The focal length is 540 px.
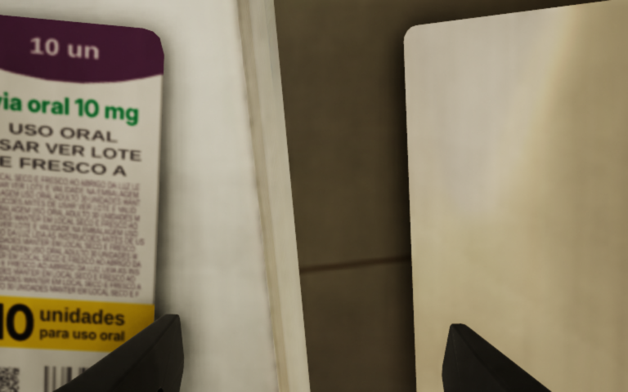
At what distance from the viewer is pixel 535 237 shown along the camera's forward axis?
207 mm

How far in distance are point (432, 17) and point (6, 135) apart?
0.624 feet

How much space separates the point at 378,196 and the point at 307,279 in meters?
0.057

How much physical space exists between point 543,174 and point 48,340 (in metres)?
0.170

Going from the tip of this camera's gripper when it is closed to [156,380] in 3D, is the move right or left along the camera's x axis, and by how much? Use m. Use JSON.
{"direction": "left", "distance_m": 0.028}

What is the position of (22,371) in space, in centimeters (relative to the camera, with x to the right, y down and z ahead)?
(-6.7, 4.0, 12.3)

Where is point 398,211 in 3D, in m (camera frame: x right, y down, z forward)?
(0.042, 0.008, 0.268)

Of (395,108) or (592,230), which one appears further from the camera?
(395,108)

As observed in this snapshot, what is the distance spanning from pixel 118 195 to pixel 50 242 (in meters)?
0.019

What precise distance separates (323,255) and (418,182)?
0.222ft

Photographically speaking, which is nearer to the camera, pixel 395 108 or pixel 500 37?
pixel 500 37

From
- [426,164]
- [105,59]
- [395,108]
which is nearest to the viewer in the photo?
[105,59]

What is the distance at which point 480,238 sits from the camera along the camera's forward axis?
22.1cm

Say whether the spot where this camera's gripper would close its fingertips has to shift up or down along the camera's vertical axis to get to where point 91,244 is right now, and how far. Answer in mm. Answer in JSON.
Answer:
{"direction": "up", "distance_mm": 20}

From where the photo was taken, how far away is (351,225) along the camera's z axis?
270 mm

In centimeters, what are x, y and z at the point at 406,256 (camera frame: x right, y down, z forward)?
(4.7, 3.0, 27.3)

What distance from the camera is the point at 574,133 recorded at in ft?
0.622

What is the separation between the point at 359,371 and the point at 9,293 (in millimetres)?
205

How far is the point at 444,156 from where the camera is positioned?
22.3 cm

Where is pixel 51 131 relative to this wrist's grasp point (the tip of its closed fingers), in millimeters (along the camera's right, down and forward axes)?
(-56, -44, 2)

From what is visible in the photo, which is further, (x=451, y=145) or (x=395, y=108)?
(x=395, y=108)

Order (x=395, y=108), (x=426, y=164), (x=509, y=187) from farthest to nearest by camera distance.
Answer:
(x=395, y=108) > (x=426, y=164) > (x=509, y=187)

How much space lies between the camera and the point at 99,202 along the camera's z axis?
4.65 inches

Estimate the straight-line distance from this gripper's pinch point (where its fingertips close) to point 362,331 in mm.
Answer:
177

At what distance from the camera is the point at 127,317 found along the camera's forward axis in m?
0.123

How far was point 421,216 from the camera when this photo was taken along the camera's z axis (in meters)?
0.237

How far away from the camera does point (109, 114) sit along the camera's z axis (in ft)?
0.377
